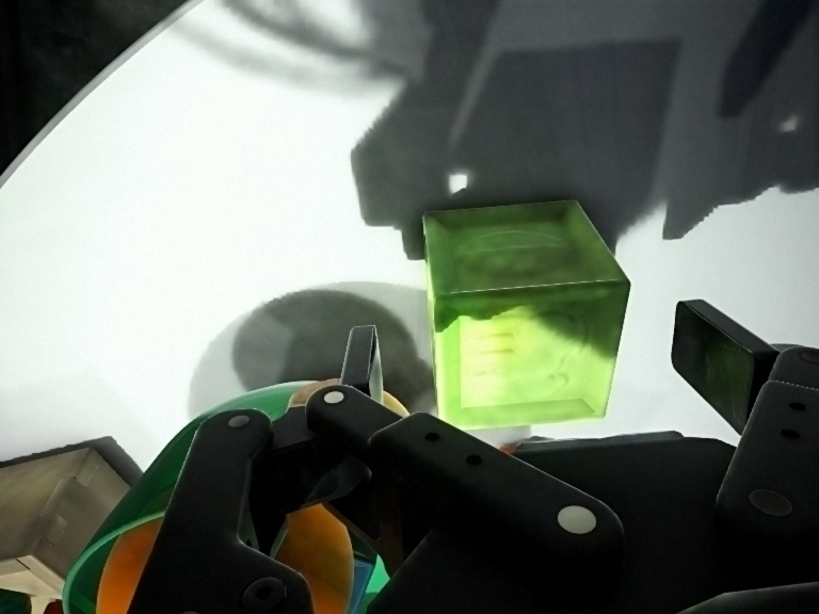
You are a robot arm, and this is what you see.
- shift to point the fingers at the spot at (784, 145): Right: 9.2 cm, up: 5.0 cm.
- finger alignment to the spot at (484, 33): Left: 1.1 cm, up: 8.3 cm.
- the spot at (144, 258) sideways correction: Left: 12.9 cm.
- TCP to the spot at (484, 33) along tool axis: 2.2 cm.
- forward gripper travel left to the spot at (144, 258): 3.9 cm.
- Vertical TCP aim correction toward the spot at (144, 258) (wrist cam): Up.
